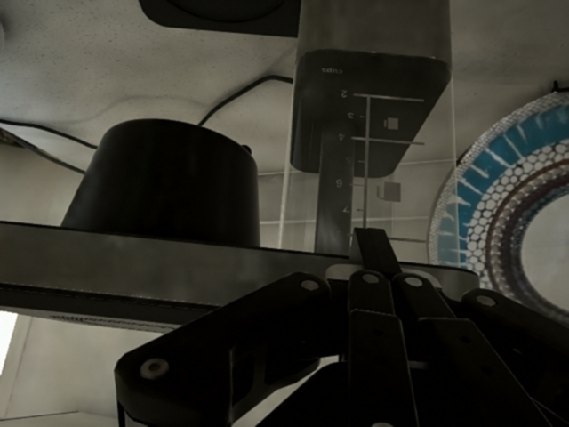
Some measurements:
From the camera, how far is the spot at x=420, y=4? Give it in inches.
The spot at x=420, y=4 sits about 9.7 in away.
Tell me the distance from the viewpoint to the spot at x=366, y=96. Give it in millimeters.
Approximately 226 mm.
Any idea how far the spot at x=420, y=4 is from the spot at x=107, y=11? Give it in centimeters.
Roughly 38.5 cm in a straight line.
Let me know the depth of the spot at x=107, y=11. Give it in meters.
I'd estimate 0.488 m.
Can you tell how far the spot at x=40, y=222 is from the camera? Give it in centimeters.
The camera is 110.4 cm from the spot at x=40, y=222.
